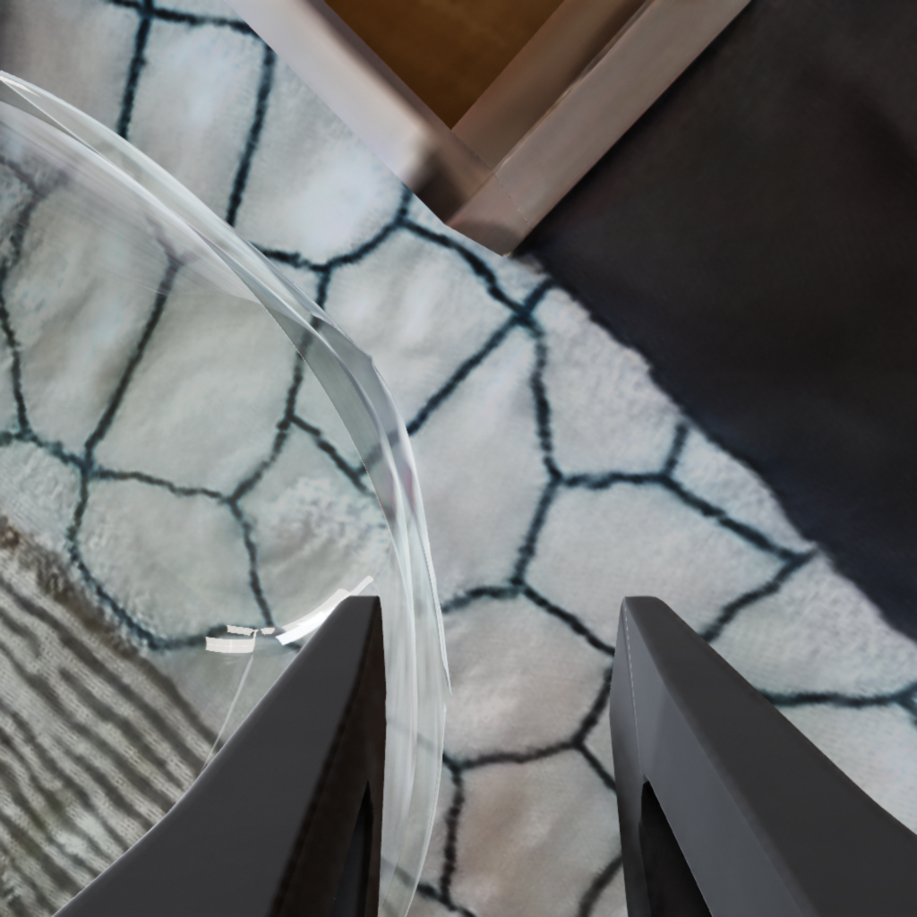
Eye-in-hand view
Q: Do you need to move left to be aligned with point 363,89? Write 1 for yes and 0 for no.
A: 1
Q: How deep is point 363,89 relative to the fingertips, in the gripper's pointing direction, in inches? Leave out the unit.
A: 0.7
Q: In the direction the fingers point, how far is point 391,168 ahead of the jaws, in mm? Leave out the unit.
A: 15
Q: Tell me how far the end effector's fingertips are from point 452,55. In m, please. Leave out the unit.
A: 0.085
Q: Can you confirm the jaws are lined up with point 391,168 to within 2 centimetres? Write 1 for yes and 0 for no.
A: 0
